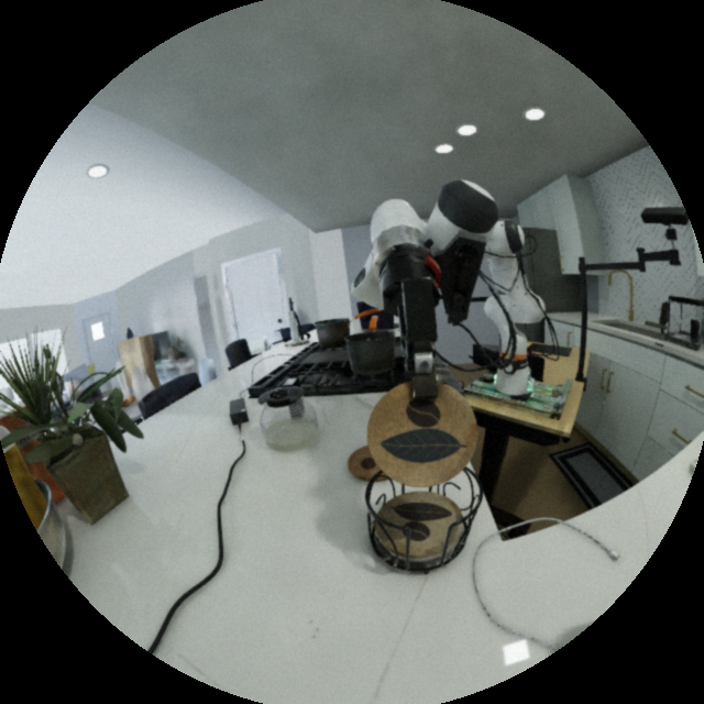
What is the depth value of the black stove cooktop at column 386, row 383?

70.9 cm

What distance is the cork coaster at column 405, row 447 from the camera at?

19.8 cm

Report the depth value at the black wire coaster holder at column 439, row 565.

17.9 cm

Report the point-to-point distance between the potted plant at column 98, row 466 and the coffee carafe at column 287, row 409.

38.6 cm

